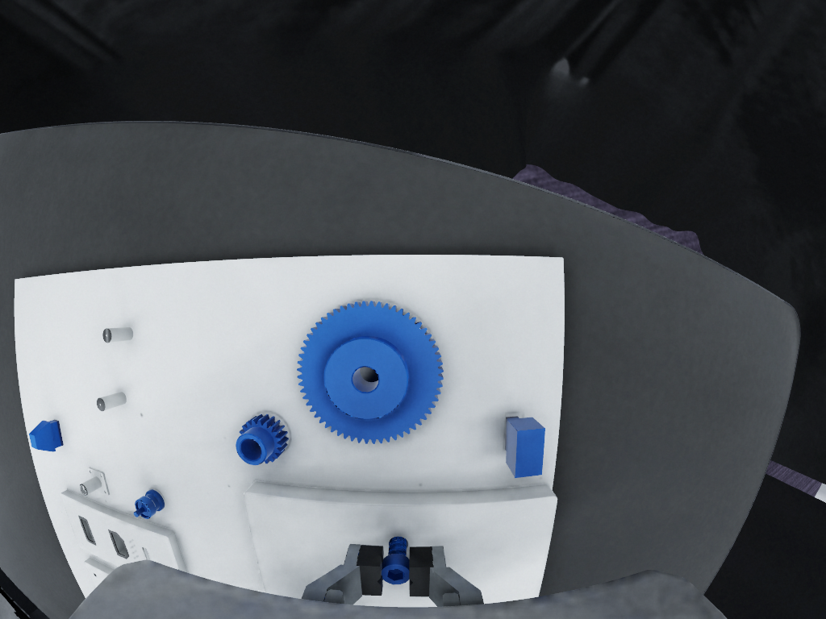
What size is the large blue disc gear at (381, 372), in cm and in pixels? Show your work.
True size ≈ 6.0 cm
Edge pixels: (301, 372), (441, 372)
Size in pixels = 441 - 301 = 140 px
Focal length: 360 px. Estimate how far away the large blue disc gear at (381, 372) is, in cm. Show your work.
Distance = focal length × true size / size in pixels = 360 × 6.0 / 140 = 15.4 cm
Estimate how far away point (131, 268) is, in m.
0.161
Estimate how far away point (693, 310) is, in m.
0.167
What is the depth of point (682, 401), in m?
0.167
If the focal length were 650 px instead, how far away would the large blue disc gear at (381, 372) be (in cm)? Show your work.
Distance = focal length × true size / size in pixels = 650 × 6.0 / 140 = 27.9 cm
